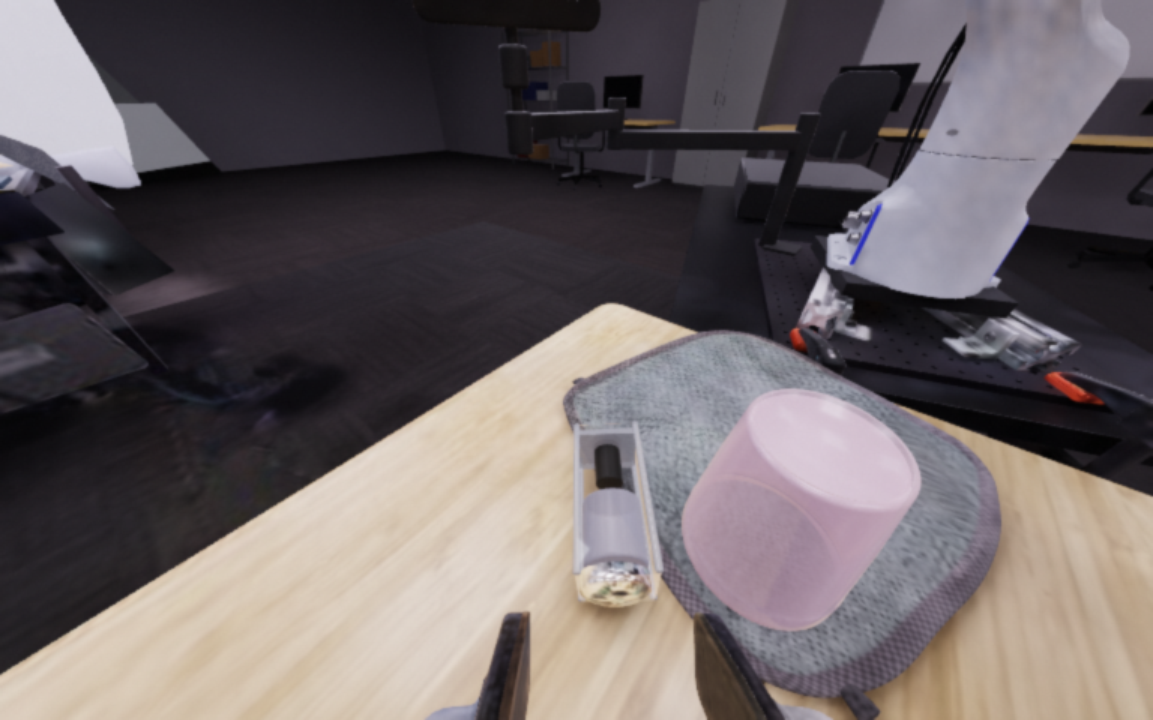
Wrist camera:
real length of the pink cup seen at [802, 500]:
101 mm.
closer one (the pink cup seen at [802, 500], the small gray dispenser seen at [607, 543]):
The pink cup.
